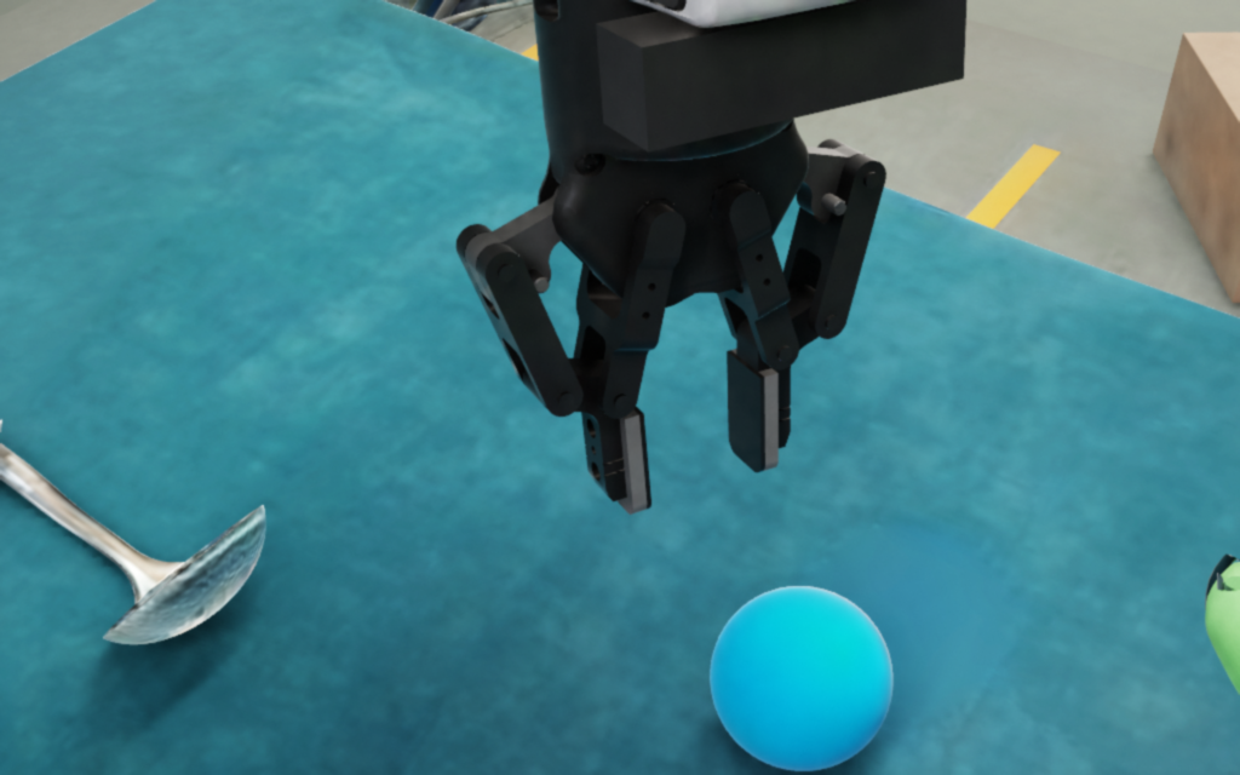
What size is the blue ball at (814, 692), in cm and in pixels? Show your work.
True span: about 6.1 cm
Edges: (735, 612), (866, 744)
Span in pixels = sqrt((866 - 735)^2 + (744 - 612)^2) = 186 px
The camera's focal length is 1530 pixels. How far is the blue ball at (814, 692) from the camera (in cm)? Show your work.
Depth = focal length * true span / span in pixels = 1530 * 6.1 / 186 = 50.2 cm
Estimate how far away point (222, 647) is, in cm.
57.9
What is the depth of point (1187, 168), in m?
2.074
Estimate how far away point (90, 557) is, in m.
0.614
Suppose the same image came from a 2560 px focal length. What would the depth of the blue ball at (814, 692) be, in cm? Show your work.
Depth = focal length * true span / span in pixels = 2560 * 6.1 / 186 = 84.0 cm
